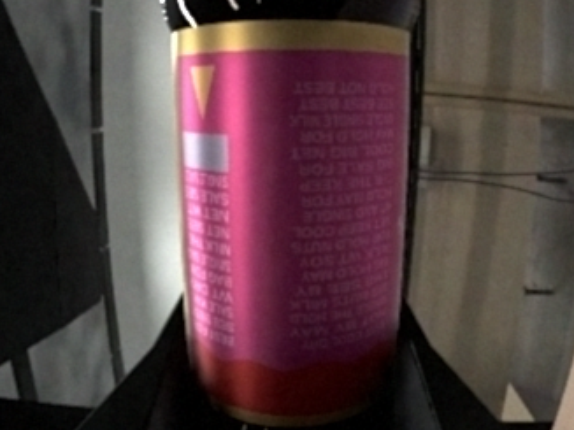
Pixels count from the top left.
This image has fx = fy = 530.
In three-dimensional space, how far apart are the spot at pixel 390,2 and the soy sauce bottle near 288,153? Measure in centimetres. ~4.0 cm
In three-dimensional space, how far apart are the spot at pixel 209,257 and the spot at pixel 172,25? Measure in centimetres. ~5.6 cm
In three-dimensional space, how far apart are the spot at pixel 272,192 and the spot at pixel 406,360? Measure in centimetres. ~6.3 cm
In three-dimensional space, how far apart are the spot at pixel 457,397 and the spot at pixel 225,320? Measure in centimetres. ~5.9 cm
